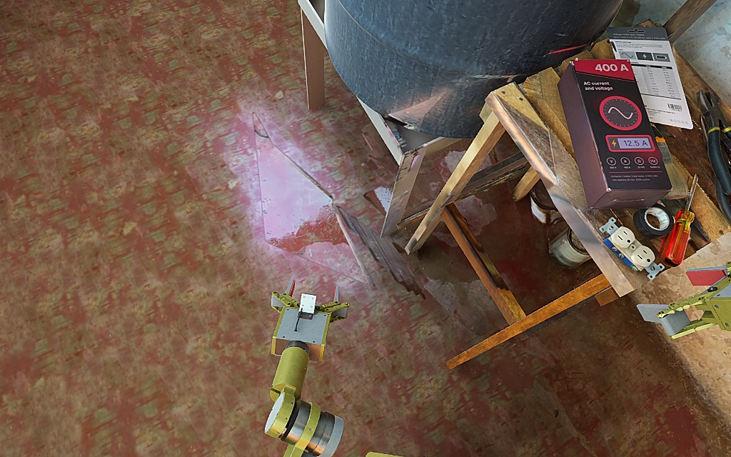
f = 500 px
(1) How far does the camera sit from the metal can at pixel (562, 260)?
Solution: about 1.56 m
(2) How far does the camera sit from the black-handled pliers at pixel (723, 203)?
Solution: about 0.80 m
(3) How far does the camera sit from the black pliers at pixel (704, 102)?
Solution: about 0.86 m
(4) How far does the camera sit from the point at (323, 413)?
Solution: about 0.75 m
(5) How far does the camera sit from the black tape roll at pixel (665, 228)?
Solution: about 0.77 m
(6) How far does the camera sit from the point at (352, 285)?
Solution: about 1.53 m
